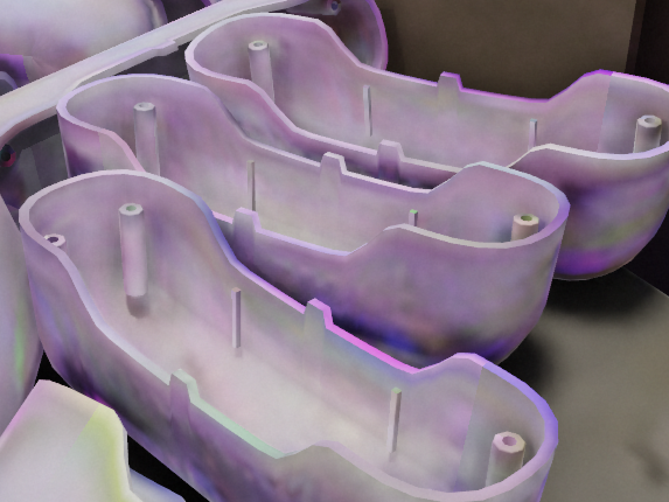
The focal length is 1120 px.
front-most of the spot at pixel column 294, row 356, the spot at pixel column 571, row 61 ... the spot at pixel column 294, row 356
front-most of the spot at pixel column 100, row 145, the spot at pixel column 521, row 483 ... the spot at pixel column 521, row 483
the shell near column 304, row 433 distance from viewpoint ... 17.2 cm
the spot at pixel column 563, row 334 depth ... 18.9 cm
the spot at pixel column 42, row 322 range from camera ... 17.3 cm
